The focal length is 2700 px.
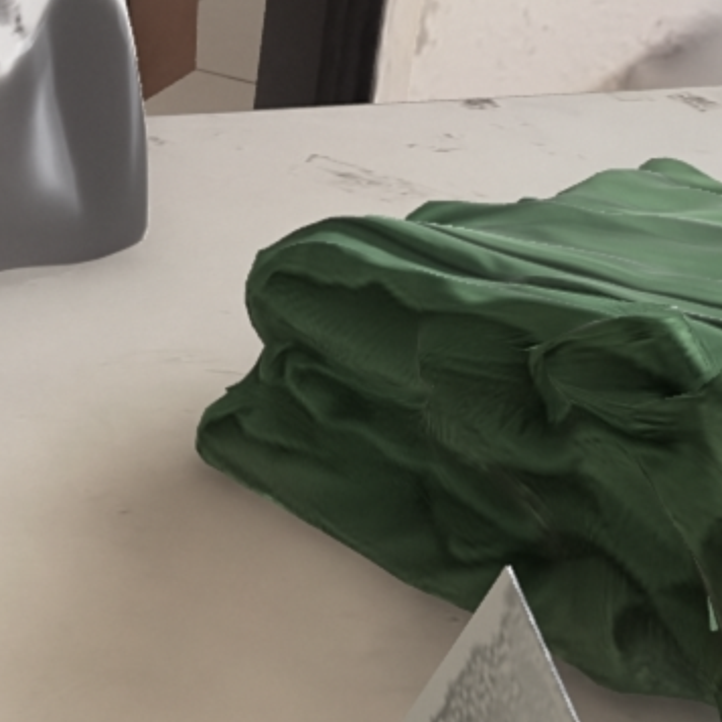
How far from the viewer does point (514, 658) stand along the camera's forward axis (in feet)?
1.041

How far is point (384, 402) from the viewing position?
52.7 cm

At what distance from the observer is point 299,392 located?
1.767 feet

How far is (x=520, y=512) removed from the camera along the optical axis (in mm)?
512

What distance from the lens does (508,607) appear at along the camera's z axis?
1.043ft

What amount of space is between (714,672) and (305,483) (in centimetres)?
9.5

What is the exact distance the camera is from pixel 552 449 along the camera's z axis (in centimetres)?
49.3

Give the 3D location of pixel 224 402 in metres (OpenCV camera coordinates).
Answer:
(-0.028, 0.009, 0.554)

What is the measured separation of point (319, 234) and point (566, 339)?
7.8cm

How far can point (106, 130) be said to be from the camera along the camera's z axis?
637mm

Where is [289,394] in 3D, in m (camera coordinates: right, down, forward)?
(-0.014, 0.007, 0.540)

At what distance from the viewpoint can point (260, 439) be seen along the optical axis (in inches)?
21.57

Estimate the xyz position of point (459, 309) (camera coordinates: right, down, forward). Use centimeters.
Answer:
(1.8, -1.0, 50.6)

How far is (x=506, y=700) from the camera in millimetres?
319

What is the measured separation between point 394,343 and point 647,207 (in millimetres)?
131
